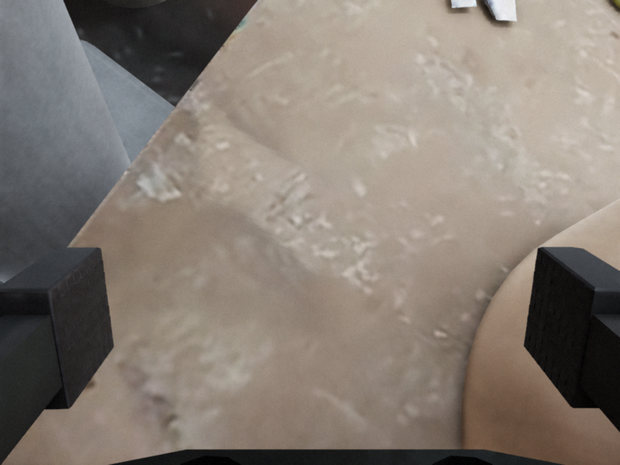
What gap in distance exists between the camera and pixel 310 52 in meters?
0.280

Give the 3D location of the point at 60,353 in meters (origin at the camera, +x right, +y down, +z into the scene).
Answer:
(-0.034, 0.016, 0.069)

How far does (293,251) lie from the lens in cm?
24.5

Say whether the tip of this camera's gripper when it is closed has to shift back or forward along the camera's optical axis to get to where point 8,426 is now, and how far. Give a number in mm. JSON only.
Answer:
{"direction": "back", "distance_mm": 25}

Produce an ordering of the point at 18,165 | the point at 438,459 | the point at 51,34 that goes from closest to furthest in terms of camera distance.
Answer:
1. the point at 438,459
2. the point at 51,34
3. the point at 18,165

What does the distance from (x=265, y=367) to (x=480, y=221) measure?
13.3 cm

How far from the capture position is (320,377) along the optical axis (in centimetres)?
23.0

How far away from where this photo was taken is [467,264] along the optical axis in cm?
25.7

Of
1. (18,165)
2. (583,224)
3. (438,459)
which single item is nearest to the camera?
(438,459)

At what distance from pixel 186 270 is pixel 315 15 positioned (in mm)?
162

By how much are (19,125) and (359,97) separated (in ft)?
0.574

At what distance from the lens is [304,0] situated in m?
0.289

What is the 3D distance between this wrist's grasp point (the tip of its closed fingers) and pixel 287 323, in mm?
155

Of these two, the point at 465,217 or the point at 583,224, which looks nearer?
the point at 583,224

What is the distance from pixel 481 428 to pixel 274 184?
14.5 cm

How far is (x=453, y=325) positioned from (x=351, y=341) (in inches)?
2.02

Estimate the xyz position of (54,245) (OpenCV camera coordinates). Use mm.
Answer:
(-192, 10, 382)

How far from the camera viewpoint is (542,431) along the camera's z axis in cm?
16.7

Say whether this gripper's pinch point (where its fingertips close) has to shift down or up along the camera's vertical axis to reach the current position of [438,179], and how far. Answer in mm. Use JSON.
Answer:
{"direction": "up", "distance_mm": 39}

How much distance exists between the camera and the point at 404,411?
0.231 metres

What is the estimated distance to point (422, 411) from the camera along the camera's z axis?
9.15 inches

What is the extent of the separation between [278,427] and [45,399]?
0.554 ft

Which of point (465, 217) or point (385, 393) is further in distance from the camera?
point (465, 217)

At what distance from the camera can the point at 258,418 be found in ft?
0.724

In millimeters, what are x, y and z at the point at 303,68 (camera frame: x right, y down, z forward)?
(-4, -89, 276)

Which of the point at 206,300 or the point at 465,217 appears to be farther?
the point at 465,217

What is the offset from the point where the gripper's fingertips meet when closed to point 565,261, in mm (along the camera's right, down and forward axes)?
(36, -7, -8)
